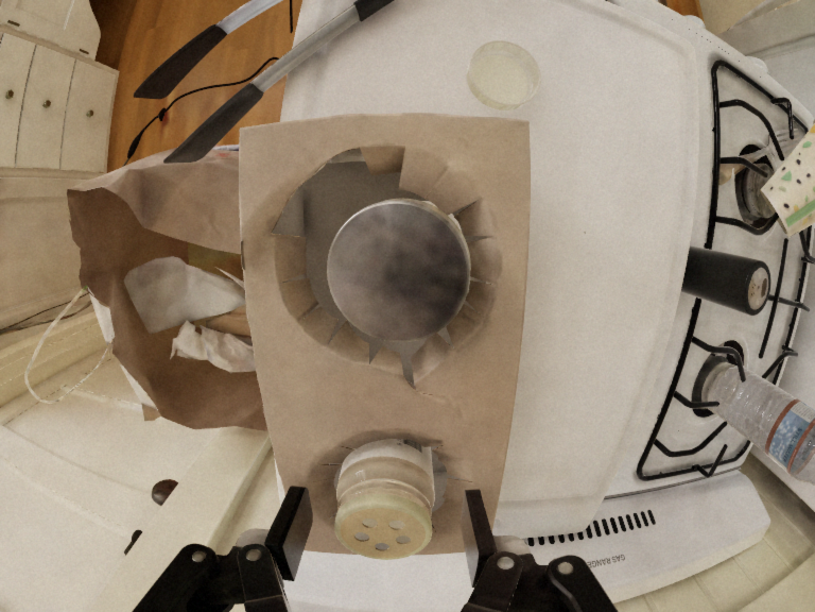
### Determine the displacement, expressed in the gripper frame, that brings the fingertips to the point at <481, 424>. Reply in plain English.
The hand-frame displacement from the fingertips to the point at <481, 424> is 4.1 cm right, 3.1 cm up and 1.0 cm forward.

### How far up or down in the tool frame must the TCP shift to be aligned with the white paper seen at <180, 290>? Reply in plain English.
The gripper should go 5.6 cm up.

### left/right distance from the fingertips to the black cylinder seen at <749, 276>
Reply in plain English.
Approximately 22.9 cm right.

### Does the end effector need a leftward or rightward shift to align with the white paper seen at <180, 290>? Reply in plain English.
The white paper seen at <180, 290>? left.

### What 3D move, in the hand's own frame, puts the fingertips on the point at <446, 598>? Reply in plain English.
In gripper coordinates, the offset from the fingertips to the point at <446, 598> is 4.1 cm right, 17.1 cm down and 5.3 cm forward.

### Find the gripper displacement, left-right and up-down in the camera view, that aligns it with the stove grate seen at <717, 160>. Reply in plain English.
Adjust 29.2 cm right and 19.7 cm up.

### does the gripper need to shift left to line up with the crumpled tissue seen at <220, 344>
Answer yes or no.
Yes.

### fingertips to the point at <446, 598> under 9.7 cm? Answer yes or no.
No.

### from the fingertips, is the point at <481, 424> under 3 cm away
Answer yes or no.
No.

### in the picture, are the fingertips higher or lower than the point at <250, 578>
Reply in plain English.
In the picture, the fingertips appear higher than the point at <250, 578>.

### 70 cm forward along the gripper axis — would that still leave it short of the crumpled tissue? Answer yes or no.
No.

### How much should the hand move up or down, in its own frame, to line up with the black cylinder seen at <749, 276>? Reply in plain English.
Go 9.7 cm up.

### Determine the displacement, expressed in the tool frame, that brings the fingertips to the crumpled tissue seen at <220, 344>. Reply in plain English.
The gripper should go 24.4 cm left, 2.3 cm down and 29.4 cm forward.

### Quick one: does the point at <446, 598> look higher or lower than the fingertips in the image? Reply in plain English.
The point at <446, 598> is lower in the image.

